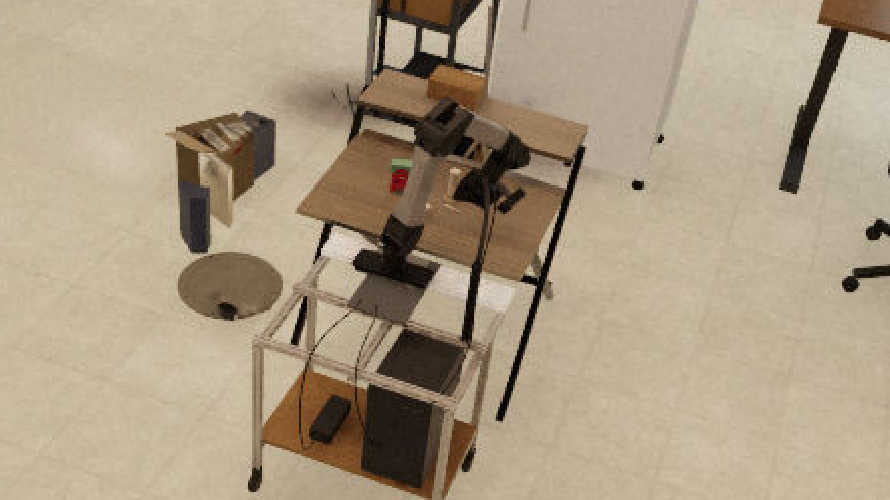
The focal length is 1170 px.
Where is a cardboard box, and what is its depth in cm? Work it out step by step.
Pixel: (445, 79)
Endpoints: (427, 79), (484, 95)
Span in the image = √((484 − 427)² + (95 − 79)²) = 59 px
Real span ≈ 16.6 cm
Depth = focal length × real span ÷ span in the image = 1170 × 16.6 ÷ 59 = 329.2 cm
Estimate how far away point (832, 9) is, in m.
4.047
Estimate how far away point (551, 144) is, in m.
3.256
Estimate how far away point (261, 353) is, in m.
2.756
